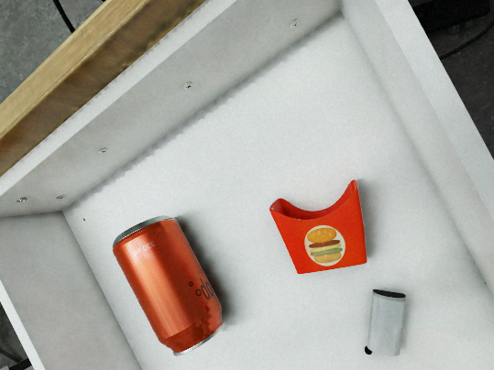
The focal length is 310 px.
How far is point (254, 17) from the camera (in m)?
0.212
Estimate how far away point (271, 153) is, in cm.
28.9
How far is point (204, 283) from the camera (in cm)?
29.2
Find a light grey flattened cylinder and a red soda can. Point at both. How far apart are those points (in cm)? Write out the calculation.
Light grey flattened cylinder: at (387, 316), depth ~ 26.2 cm
Red soda can: at (158, 240), depth ~ 27.4 cm
Offset in the image plane ~ 20.8 cm
Depth offset = 27.4 - 26.2 = 1.2 cm
Distance = sqrt(offset in the image plane**2 + depth offset**2) = sqrt(20.8**2 + 1.2**2) = 20.8 cm
